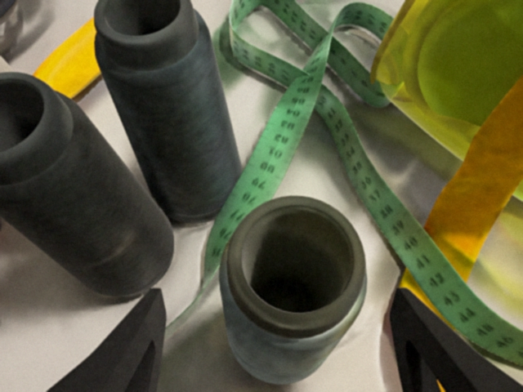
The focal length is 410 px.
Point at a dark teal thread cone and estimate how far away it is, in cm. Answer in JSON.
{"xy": [177, 76], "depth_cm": 13.2}
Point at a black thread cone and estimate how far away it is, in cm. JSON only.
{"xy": [70, 172], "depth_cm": 11.7}
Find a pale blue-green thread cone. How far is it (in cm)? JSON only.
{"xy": [265, 290], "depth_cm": 15.8}
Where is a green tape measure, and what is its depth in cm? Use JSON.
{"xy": [364, 175], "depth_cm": 22.1}
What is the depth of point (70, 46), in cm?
24.0
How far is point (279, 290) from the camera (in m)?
0.158
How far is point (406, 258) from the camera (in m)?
0.208
